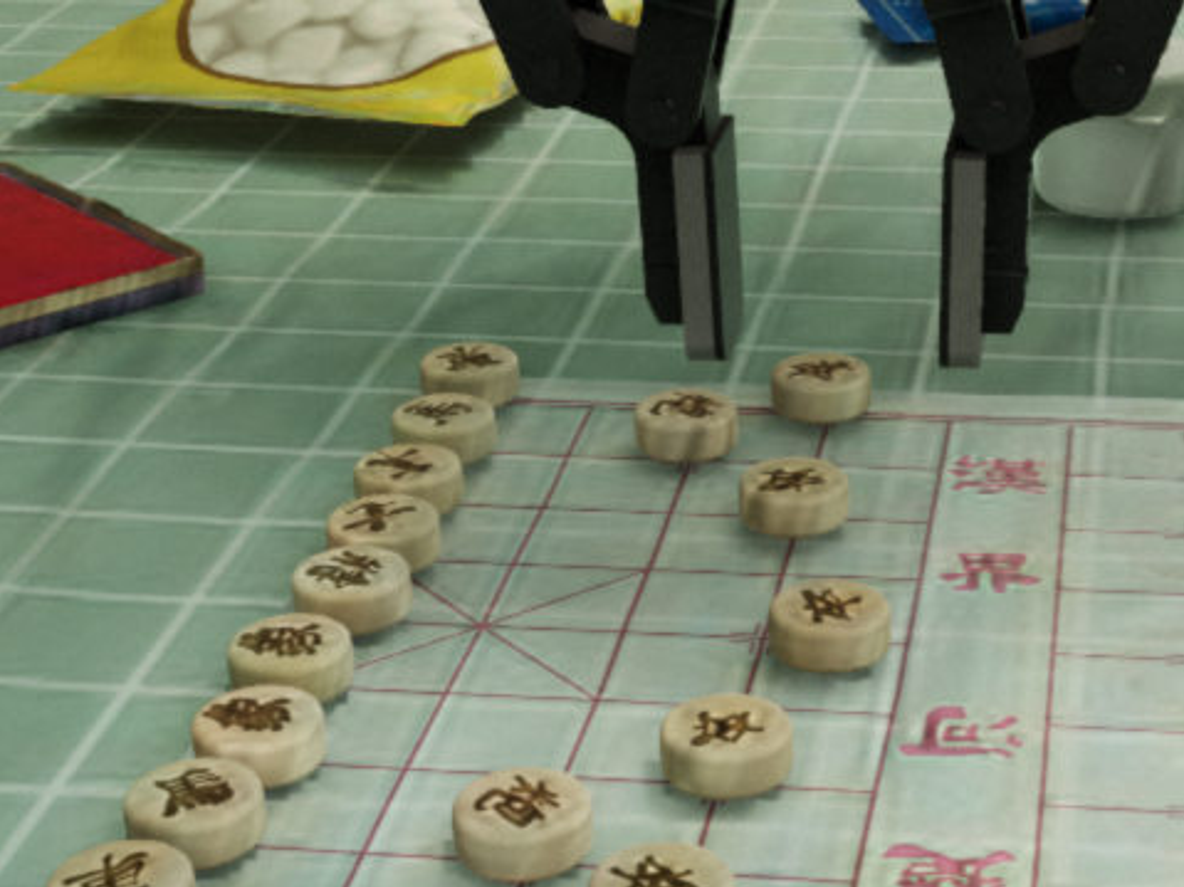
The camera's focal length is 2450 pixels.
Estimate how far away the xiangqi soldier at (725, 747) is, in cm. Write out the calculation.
Actual span ≈ 2.5 cm
Endpoints: (659, 747), (792, 747)
Span in pixels = 792 - 659 = 133 px
Depth = focal length · actual span / span in pixels = 2450 · 2.5 / 133 = 46.1 cm
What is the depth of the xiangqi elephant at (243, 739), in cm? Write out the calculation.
Actual span ≈ 2.5 cm
Endpoints: (193, 746), (326, 729)
Span in pixels = √((326 - 193)² + (746 - 729)²) = 134 px
Depth = focal length · actual span / span in pixels = 2450 · 2.5 / 134 = 45.7 cm
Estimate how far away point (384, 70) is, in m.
0.823
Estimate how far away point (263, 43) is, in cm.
84.2
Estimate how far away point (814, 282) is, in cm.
70.5
